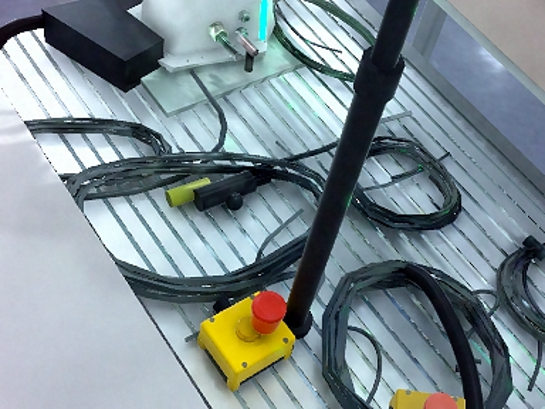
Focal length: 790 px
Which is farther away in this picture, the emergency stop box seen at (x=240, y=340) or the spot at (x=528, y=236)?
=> spot at (x=528, y=236)
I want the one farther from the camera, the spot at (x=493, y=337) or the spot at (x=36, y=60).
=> spot at (x=36, y=60)
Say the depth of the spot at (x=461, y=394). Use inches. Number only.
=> 35.3
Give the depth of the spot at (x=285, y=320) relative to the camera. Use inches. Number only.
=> 35.2
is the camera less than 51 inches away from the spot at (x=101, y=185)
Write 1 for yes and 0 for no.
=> 1
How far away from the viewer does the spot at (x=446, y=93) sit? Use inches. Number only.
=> 47.4
